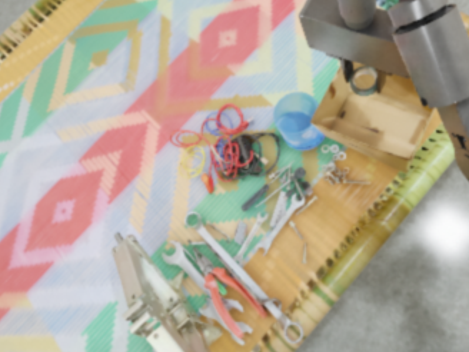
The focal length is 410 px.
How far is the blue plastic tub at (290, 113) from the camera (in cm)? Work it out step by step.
True span: about 11.0 cm
Edge pixels: (293, 93), (301, 147)
Apparent span = sqrt((301 - 293)^2 + (147 - 93)^2) = 55 px
Distance from the camera = focal length * true span / apparent span = 410 * 11.0 / 55 = 82.0 cm
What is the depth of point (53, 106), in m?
1.074
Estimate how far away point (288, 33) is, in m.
0.969
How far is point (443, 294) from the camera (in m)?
1.094
